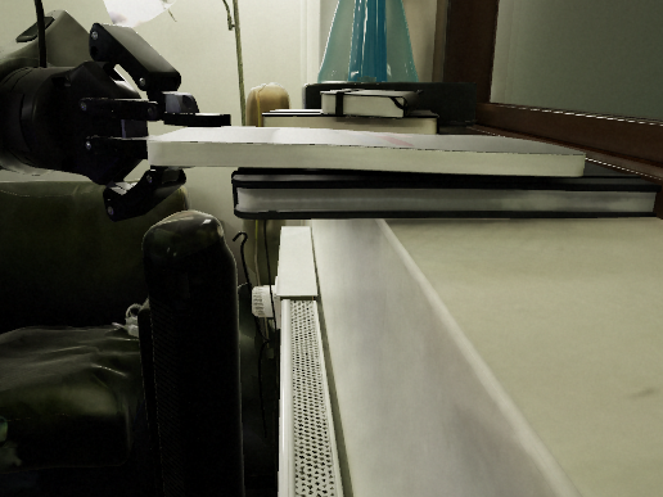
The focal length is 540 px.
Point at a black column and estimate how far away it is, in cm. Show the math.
Pixel: (215, 450)
Endpoints: (155, 384), (240, 377)
Size in pixels = sqrt((240 - 155)**2 + (384 - 377)**2) = 85 px
Physical size ~ 16.3 cm
Distance from the camera = focal length * physical size / size in pixels = 540 * 16.3 / 85 = 103.6 cm
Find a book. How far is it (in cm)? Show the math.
Pixel: (283, 143)
Endpoints: (148, 144), (585, 156)
Size in pixels = sqrt((585 - 148)**2 + (156 - 144)**2) = 437 px
Physical size ~ 18.8 cm
Distance from the camera = focal length * physical size / size in pixels = 540 * 18.8 / 437 = 23.2 cm
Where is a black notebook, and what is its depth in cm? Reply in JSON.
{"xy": [362, 104], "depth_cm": 39.9}
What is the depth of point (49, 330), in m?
1.59
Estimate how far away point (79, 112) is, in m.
0.36
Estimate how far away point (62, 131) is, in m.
0.37
